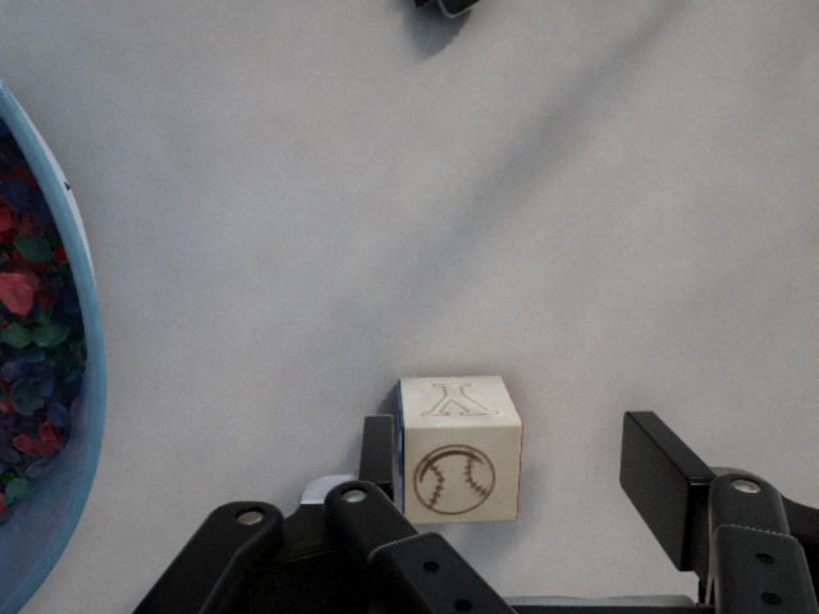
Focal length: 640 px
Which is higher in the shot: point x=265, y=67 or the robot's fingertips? point x=265, y=67
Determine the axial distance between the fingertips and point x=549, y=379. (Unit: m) 0.024 metres
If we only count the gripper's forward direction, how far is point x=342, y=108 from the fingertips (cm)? 1.7 centimetres
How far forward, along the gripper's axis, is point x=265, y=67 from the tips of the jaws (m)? 0.015 metres
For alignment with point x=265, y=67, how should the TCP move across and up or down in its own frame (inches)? left 2.4 inches, up 3.8 inches
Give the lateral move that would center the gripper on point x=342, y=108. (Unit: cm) left 4.2 centimetres
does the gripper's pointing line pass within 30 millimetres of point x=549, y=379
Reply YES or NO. YES
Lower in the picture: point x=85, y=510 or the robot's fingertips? point x=85, y=510
